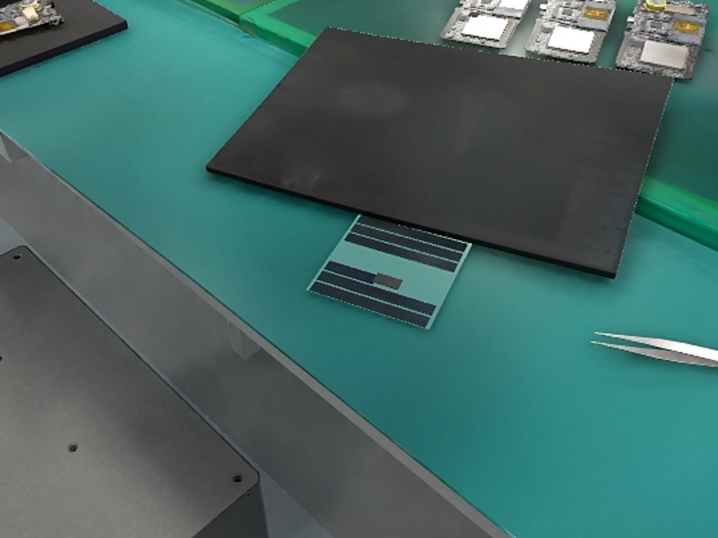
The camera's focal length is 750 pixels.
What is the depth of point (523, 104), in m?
0.678
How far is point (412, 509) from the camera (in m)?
1.197
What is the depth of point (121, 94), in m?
0.776
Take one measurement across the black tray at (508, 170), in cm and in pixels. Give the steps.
Physical size ≈ 34.4 cm
Edge pixels: (276, 85), (643, 178)
Size in pixels = √((643 - 276)² + (178 - 85)²) = 379 px
